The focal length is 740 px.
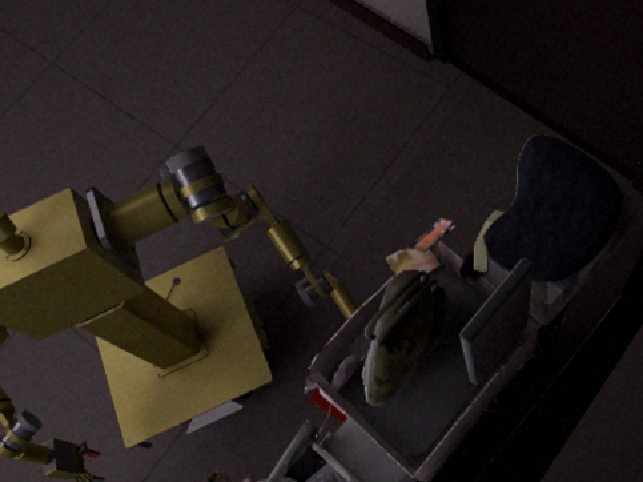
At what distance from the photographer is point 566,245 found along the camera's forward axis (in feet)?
4.482

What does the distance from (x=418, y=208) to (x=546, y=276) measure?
134.4 cm

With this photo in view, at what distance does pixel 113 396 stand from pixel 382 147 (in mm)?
1311

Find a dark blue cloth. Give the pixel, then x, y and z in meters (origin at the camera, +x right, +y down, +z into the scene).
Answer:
(581, 220), at (0.491, -0.039, 1.375)

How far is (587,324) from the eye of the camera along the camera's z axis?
2.409 metres

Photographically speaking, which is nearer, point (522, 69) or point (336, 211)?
point (522, 69)

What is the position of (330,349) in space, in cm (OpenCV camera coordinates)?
(2.0, 22.5, 153.7)

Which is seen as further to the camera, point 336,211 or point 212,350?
point 336,211

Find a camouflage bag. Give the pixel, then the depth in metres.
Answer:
(397, 349), 1.264 metres

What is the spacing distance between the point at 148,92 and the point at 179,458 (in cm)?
153.0

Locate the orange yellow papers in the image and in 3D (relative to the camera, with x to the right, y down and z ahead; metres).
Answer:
(416, 257), at (0.195, 0.034, 1.515)

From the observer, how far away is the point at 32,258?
1.619m

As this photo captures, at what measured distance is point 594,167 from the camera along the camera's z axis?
55.68 inches

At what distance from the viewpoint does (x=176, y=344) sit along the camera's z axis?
2.237 m

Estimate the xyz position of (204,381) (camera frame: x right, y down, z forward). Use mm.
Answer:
(-365, 439, 2340)

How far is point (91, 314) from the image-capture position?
1.861 m

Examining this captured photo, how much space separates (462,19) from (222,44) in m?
1.085

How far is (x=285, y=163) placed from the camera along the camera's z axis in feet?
9.528

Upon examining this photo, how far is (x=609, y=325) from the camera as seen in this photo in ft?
7.845

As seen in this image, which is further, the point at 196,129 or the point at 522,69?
the point at 196,129
